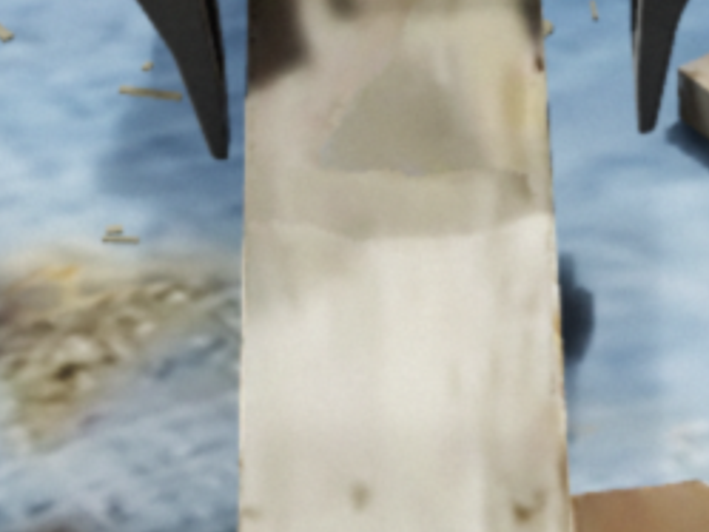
- The point at <568, 516>: less than 0.36 m from camera?
- No
- Range to the point at <476, 462>? Answer in metres. Round it.
- 0.86 m
- what depth is the point at <368, 260> at
Answer in metres. Round it.
- 0.90 m
- Tell me the distance from the viewpoint to the point at <64, 9>. Answer in metres. Round it.
- 1.07 m
- How far does the camera sit from the point at <4, 294>? Answer in metres. Round it.
- 0.98 m
